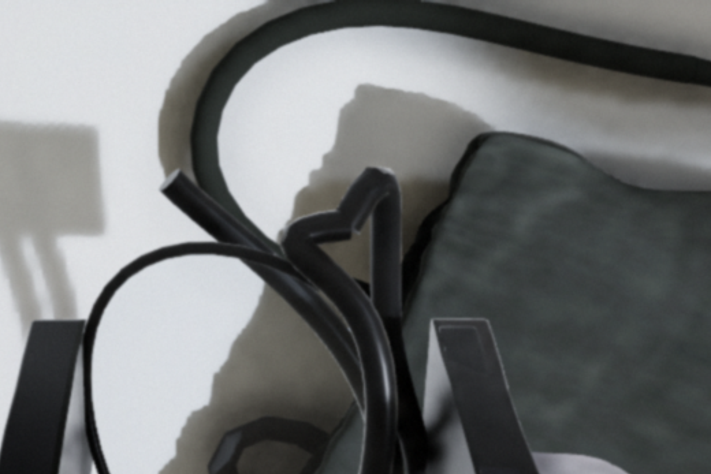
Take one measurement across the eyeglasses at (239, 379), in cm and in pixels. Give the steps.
Real size ~ 4.2 cm
Opposite edges: (83, 380), (411, 378)
Size in the image = sqrt((411 - 83)**2 + (380 - 378)**2) = 328 px
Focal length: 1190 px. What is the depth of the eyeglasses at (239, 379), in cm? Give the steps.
Distance = focal length * real size / size in the image = 1190 * 4.2 / 328 = 15.2 cm
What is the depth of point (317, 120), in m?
0.21
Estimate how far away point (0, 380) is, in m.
0.23
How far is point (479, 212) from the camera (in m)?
0.19
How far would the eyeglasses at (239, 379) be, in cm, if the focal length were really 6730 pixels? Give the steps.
Distance = focal length * real size / size in the image = 6730 * 4.2 / 328 = 86.2 cm
